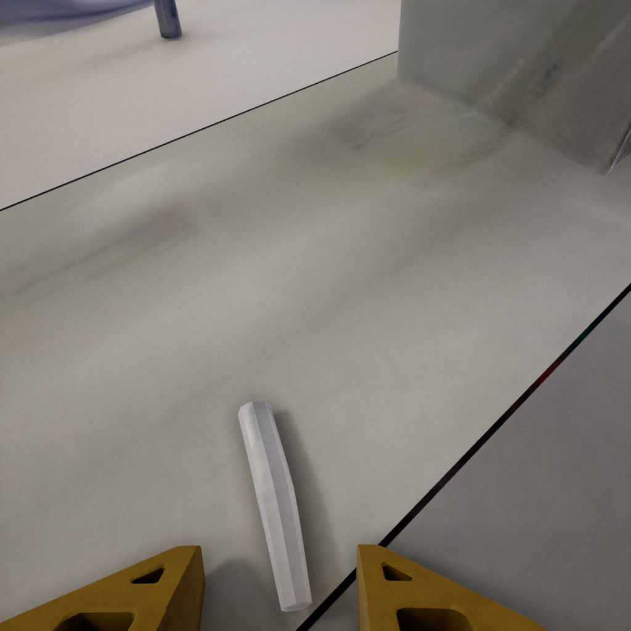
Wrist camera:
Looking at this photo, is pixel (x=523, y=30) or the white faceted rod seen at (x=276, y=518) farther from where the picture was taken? pixel (x=523, y=30)
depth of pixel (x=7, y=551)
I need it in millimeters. 98
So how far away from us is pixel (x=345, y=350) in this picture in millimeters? 131
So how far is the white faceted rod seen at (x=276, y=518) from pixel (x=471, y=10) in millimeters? 206
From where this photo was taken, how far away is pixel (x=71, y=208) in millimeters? 170
